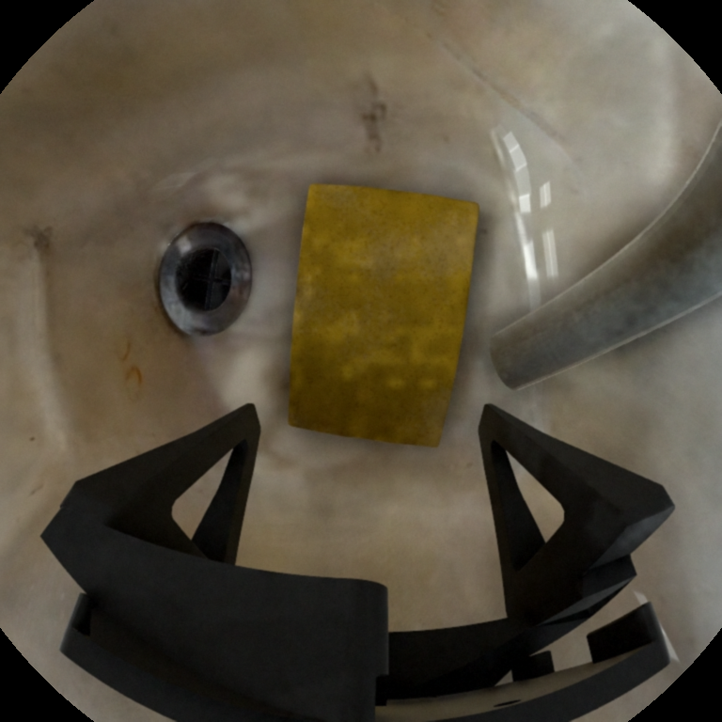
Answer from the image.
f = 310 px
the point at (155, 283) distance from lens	152 mm
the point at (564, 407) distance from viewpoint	128 mm
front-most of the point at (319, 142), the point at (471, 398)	the point at (319, 142)
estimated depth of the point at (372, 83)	91 mm
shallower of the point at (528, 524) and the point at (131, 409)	the point at (528, 524)
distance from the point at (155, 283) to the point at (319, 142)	121 mm
